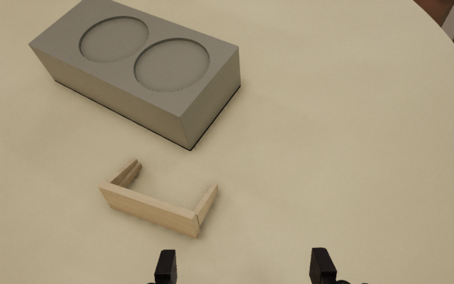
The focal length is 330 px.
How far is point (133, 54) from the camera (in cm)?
39.3
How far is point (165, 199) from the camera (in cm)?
35.7
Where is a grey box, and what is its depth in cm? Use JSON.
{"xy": [155, 93], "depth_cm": 35.4}
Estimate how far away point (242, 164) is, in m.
0.374
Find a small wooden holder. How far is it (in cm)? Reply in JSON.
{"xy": [112, 190], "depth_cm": 31.8}
